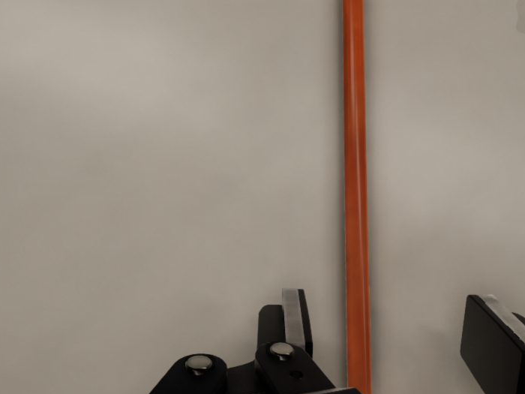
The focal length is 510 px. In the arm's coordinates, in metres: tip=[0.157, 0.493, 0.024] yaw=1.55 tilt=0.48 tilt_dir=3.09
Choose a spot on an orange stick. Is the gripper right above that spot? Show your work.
Orange stick: at (352, 227)
Spot straight below the gripper: (367, 321)
Offset right in the picture ~ -0.007 m
Offset up in the picture ~ 0.031 m
Picture right, in the arm's axes = (cos(yaw), sin(yaw)) = (cos(1.55), sin(1.55)) = (0.021, 1.000)
Picture up, in the arm's axes = (-sin(yaw), cos(yaw)) = (-1.000, 0.021)
Move = offset right * picture right + offset up * picture up = -0.007 * (0.021, 1.000) + 0.031 * (-1.000, 0.021) = (-0.031, -0.006) m
Goal = tip + move = (0.157, 0.493) + (-0.031, -0.006) = (0.126, 0.487) m
Length of the move = sqrt((-0.031)**2 + (-0.006)**2) = 0.032 m
Lined up (within 0.02 m)? 0.032 >= 0.02, so no
